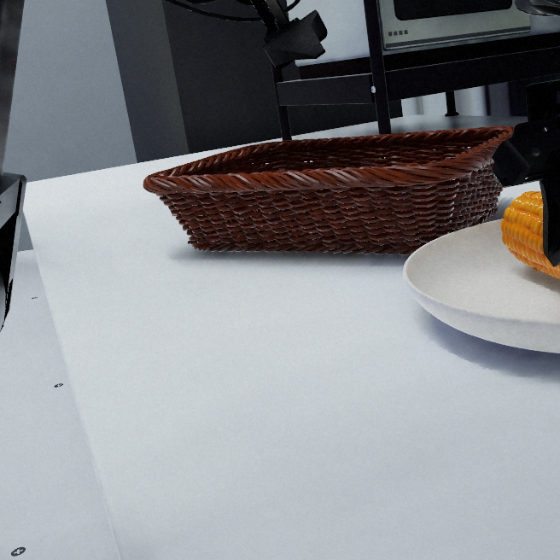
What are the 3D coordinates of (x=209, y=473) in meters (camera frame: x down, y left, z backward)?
(0.071, 0.026, -0.276)

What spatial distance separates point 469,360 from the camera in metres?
0.330

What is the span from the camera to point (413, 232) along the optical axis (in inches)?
19.45

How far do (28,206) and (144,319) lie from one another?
0.665 meters

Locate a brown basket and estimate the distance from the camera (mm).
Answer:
(368, 230), 514 mm

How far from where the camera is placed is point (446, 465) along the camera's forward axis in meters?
0.252

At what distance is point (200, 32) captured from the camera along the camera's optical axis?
4.761 ft

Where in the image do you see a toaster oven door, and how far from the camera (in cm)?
(464, 7), 104.7 cm

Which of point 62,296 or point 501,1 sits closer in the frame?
point 62,296

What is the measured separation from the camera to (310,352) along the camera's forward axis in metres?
0.371

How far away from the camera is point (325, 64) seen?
1.173 metres

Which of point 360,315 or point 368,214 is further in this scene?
point 368,214

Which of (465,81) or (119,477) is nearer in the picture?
(119,477)

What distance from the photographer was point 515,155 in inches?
11.02

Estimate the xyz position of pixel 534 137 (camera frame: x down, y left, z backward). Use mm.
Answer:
(-59, -105, -286)

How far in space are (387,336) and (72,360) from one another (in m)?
0.175

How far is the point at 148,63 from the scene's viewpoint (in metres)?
1.644

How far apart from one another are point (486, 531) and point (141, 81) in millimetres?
1692

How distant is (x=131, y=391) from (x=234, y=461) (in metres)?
0.098
